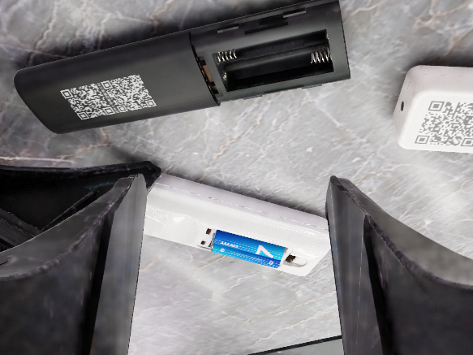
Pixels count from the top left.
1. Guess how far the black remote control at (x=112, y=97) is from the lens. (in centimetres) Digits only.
19.7
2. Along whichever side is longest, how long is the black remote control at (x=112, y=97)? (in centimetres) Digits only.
14.8
